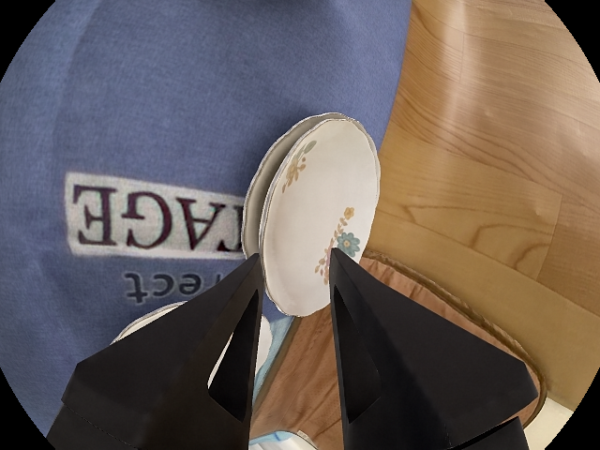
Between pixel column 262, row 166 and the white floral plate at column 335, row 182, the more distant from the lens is the white floral plate at column 335, row 182.
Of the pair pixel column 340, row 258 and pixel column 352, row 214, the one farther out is pixel column 352, row 214.
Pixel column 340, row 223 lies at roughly 16.3 centimetres from the camera.
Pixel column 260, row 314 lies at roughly 8.3 centimetres from the camera.
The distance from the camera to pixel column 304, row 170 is 11.6 centimetres.
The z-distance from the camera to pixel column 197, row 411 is 2.8 centimetres.
